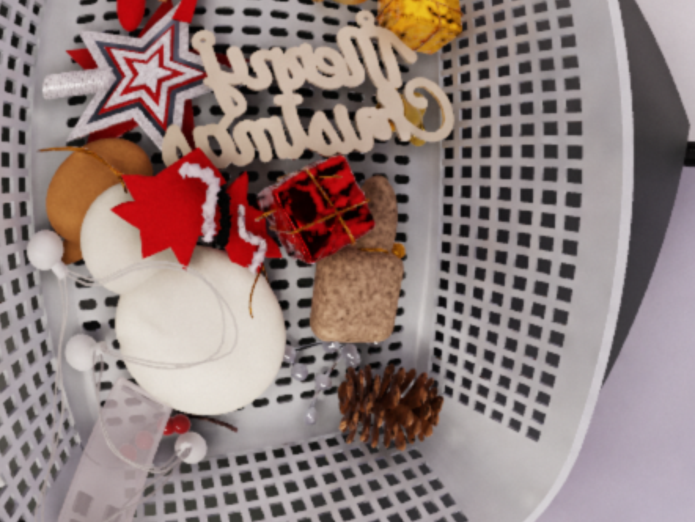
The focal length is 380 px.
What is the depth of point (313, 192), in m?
0.140
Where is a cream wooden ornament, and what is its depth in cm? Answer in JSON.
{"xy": [387, 96], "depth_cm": 15.5}
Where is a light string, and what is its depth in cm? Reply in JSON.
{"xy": [80, 356], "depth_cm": 14.0}
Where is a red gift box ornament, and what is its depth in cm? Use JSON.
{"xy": [305, 206], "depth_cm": 14.0}
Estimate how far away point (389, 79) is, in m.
0.153
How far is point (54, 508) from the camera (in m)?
0.120
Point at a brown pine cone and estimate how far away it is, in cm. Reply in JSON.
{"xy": [426, 409], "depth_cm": 17.8}
